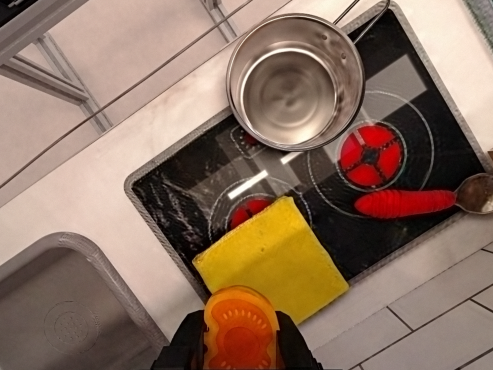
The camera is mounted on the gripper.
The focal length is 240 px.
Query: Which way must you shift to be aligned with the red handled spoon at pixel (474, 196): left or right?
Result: Right
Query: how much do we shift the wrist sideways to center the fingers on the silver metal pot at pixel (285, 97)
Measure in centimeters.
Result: Right: 3.7 centimeters
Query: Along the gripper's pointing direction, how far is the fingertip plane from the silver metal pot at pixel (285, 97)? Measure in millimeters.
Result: 60 millimeters
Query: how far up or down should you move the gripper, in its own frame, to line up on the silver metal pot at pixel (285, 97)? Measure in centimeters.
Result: Up: 15.9 centimeters
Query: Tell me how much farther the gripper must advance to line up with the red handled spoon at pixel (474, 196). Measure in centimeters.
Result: 6.1 centimeters
